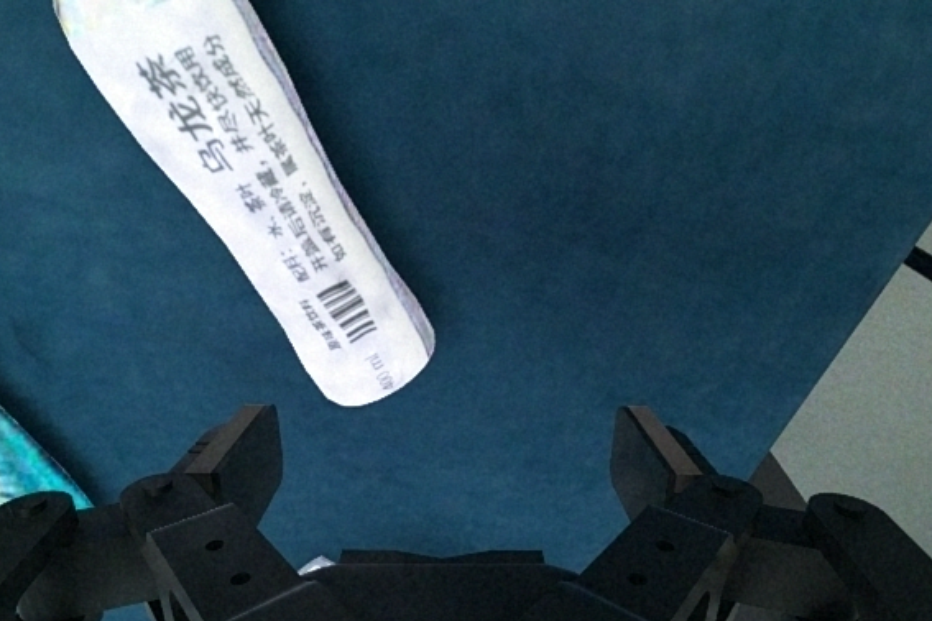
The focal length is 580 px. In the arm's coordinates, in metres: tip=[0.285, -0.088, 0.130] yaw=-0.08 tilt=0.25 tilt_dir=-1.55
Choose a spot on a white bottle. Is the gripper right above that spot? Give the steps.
White bottle: at (295, 214)
Spot straight below the gripper: (443, 221)
Error right in the picture ≈ -0.059 m
Error up in the picture ≈ 0.021 m
Picture right, in the arm's axes = (cos(yaw), sin(yaw)) = (cos(-0.08), sin(-0.08)) = (0.997, -0.080)
Picture up, in the arm's axes = (-sin(yaw), cos(yaw)) = (0.080, 0.997)
Move = error right × picture right + error up × picture up = -0.059 × (0.997, -0.080) + 0.021 × (0.080, 0.997) = (-0.057, 0.026) m
New position = tip + move = (0.285, -0.088) + (-0.057, 0.026) = (0.228, -0.062) m
Length of the move = √((-0.057)² + 0.026²) = 0.063 m
Lined up (within 0.02 m)? 0.063 ≥ 0.02, so no
